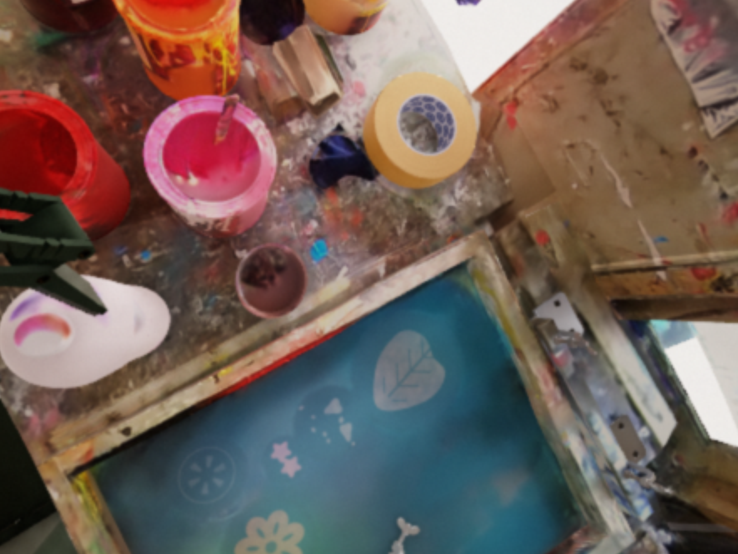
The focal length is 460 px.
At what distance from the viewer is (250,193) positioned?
426 mm

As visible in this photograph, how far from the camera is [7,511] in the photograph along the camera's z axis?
2.400 ft

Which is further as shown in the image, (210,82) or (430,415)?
(430,415)

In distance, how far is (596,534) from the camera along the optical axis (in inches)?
24.95

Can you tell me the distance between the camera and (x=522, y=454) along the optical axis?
2.070 feet

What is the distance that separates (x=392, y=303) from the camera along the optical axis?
1.942ft

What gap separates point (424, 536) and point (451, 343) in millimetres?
235

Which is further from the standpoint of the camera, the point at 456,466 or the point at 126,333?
the point at 456,466

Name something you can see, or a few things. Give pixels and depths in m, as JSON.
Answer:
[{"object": "pink ink can", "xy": [184, 156], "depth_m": 0.437}, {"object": "pale block", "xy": [325, 92], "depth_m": 0.559}]

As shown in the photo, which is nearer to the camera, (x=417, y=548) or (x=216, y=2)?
(x=216, y=2)

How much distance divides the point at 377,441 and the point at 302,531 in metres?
0.13

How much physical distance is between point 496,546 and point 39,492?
690 mm

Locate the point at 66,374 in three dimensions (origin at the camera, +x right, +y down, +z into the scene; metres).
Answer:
(-0.197, 0.062, 0.305)

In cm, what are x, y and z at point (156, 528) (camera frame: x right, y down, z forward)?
(-22.6, 26.5, 50.9)

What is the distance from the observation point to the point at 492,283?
1.959ft

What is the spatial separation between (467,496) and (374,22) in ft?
2.06

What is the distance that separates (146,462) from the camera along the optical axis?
50.9cm

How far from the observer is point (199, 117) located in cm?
44.3
